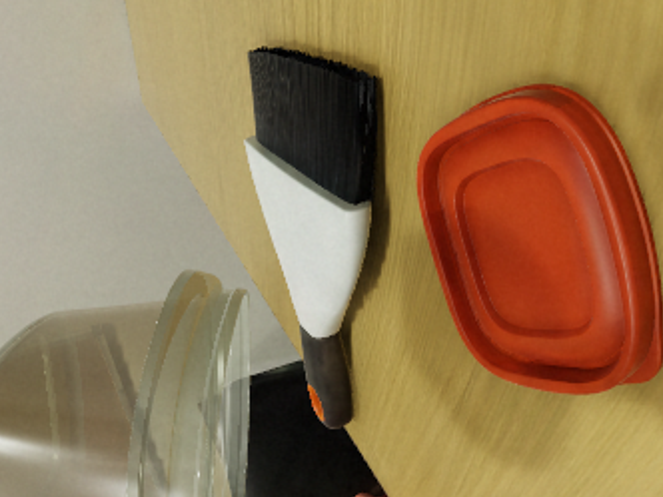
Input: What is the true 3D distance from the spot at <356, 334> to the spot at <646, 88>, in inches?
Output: About 11.2 inches
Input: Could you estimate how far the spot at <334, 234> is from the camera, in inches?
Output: About 12.6 inches
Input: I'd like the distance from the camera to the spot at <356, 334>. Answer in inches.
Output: About 16.2 inches
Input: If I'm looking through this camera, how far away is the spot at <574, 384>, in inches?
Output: About 8.1 inches
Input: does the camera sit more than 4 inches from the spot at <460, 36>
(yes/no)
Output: Yes
